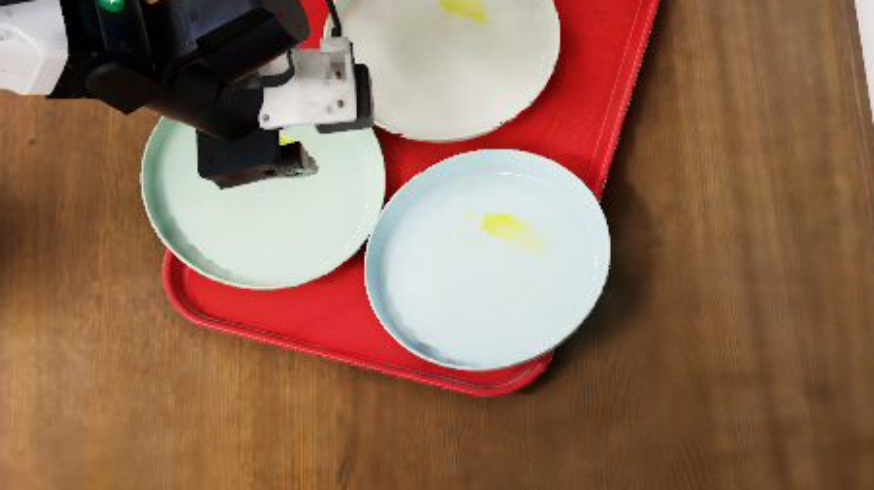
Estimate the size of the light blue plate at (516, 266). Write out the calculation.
Actual span ≈ 18.1 cm
Edges: (403, 344), (573, 174)
Apparent span = √((573 − 403)² + (344 − 174)²) = 240 px
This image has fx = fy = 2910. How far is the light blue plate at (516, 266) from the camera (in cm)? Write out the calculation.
Depth = focal length × actual span / apparent span = 2910 × 18.1 / 240 = 219.5 cm
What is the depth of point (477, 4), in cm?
229.9
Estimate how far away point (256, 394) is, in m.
2.13
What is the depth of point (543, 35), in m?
2.28
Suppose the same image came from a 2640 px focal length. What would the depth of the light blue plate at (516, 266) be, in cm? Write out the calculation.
Depth = focal length × actual span / apparent span = 2640 × 18.1 / 240 = 199.1 cm
